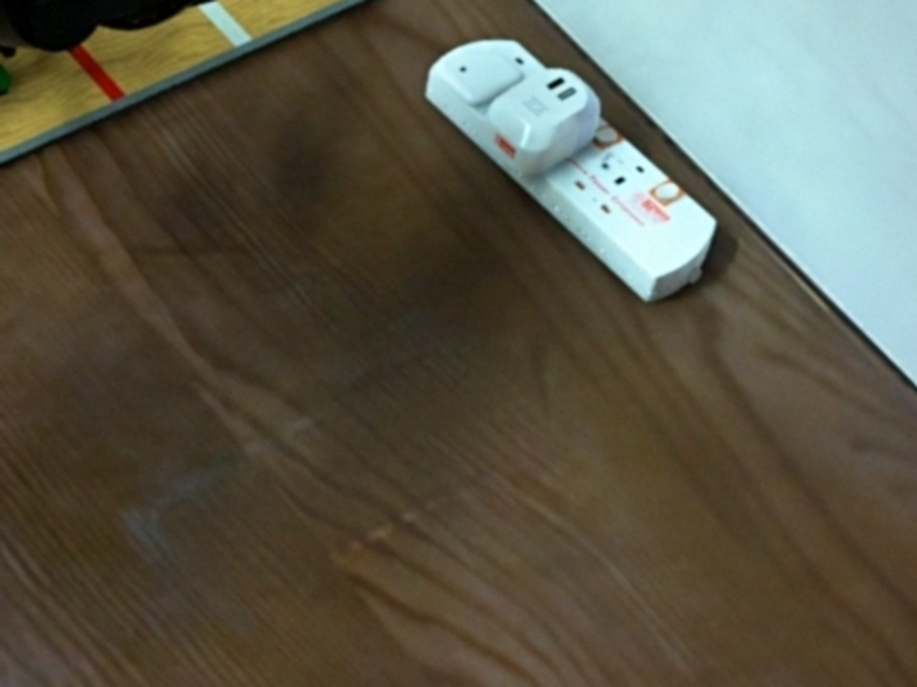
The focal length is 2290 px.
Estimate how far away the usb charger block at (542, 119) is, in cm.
133.4
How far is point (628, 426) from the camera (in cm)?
127.4
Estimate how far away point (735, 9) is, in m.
1.319
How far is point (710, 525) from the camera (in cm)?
124.1
